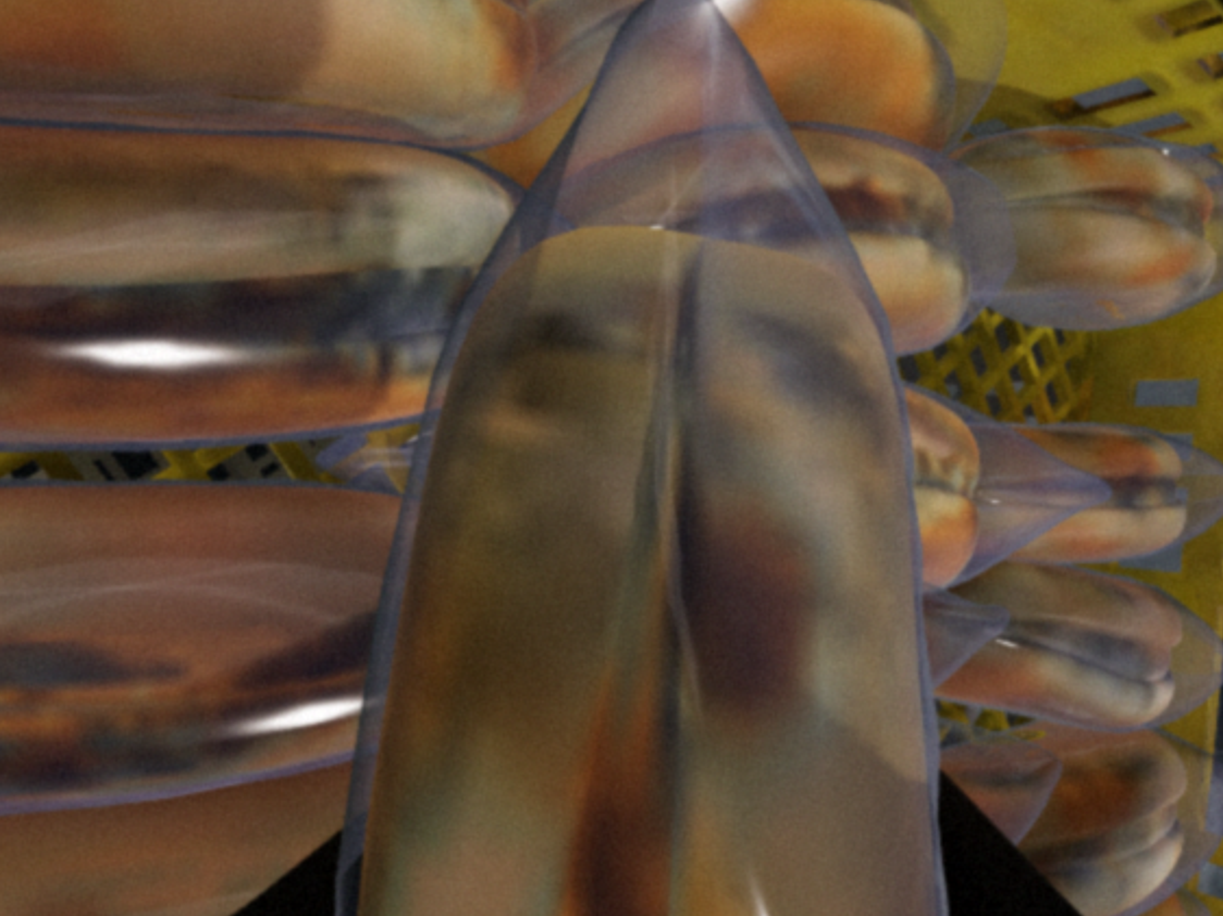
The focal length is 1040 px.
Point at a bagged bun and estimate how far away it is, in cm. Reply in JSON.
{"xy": [621, 649], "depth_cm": 5.7}
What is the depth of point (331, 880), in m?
0.083
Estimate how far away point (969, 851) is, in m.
0.088
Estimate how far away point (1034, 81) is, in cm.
32.4
